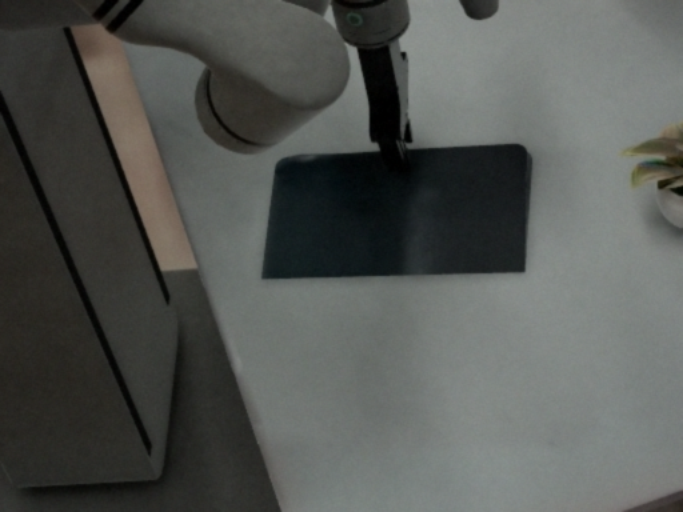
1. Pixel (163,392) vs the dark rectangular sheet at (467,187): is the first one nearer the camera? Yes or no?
no
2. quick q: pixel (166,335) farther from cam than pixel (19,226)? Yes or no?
yes
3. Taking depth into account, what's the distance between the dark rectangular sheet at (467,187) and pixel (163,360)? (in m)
0.59 m
